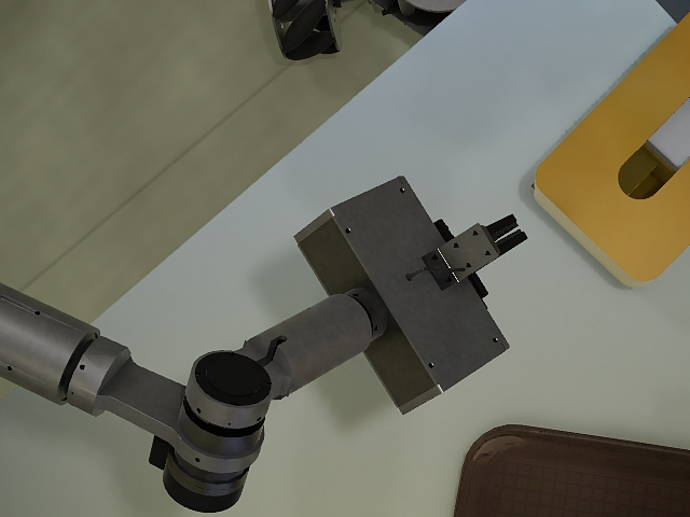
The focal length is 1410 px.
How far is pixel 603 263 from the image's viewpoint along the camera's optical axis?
4.099 feet

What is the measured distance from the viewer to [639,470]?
4.091ft

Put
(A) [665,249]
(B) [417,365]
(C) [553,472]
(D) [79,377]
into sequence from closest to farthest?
(D) [79,377]
(B) [417,365]
(A) [665,249]
(C) [553,472]

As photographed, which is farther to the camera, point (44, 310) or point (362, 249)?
point (362, 249)

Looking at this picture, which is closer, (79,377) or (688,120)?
(79,377)

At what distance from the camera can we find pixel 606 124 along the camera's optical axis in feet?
3.886

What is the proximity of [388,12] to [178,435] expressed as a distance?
44.63 inches

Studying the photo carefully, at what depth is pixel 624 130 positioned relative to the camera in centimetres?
118.2

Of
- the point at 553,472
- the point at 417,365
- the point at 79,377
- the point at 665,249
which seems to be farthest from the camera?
the point at 553,472

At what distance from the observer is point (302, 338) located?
0.866 meters

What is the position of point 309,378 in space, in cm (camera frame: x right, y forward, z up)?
(-2.2, 87.2, -7.4)

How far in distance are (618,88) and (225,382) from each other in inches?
20.20

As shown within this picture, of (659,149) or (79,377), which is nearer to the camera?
(79,377)

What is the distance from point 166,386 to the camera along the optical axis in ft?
2.873

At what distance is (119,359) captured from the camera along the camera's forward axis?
867 mm

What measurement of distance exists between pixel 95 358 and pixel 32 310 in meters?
0.051

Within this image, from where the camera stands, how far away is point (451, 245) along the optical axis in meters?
0.968

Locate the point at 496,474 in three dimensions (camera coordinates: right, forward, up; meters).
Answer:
(0.135, 1.261, -0.193)

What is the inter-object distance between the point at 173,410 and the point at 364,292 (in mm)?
152

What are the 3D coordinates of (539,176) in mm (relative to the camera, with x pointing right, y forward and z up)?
(164, 1187, 69)

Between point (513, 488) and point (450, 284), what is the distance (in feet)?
1.176

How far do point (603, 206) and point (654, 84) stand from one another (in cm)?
11.1

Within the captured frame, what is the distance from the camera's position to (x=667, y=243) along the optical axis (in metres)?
1.171
